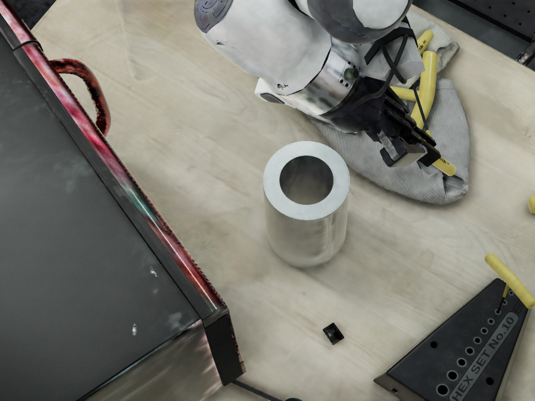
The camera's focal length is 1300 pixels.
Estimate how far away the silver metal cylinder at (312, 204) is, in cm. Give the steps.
Real size ≈ 9.8 cm
Edges: (264, 204), (348, 204)
Apparent size = 348 - 264 = 84 px
Distance from the camera = focal length × real size / apparent size = 1300 × 9.8 / 84 = 151.7 cm
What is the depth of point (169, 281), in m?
1.312
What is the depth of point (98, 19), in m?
1.774
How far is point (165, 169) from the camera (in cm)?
168.0
